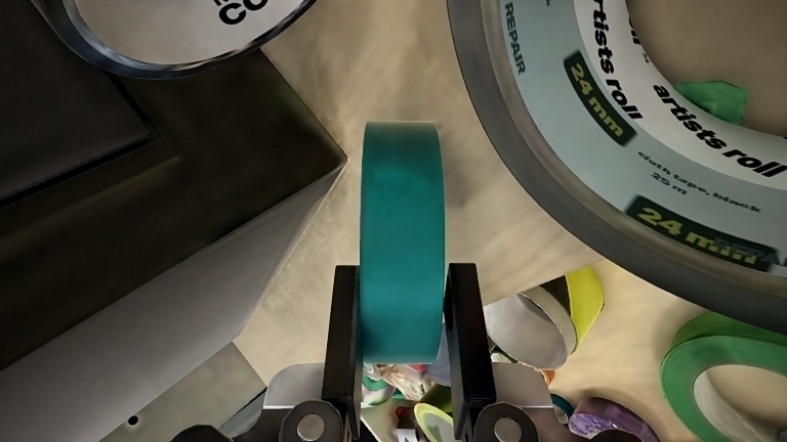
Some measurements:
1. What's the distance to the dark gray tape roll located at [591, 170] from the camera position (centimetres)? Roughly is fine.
8 cm.
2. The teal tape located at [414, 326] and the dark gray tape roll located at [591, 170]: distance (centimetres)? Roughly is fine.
6 cm.
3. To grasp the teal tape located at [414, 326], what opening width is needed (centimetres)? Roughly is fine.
2 cm.
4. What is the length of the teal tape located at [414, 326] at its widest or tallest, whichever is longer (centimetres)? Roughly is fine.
6 cm.
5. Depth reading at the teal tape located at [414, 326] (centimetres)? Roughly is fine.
11 cm.
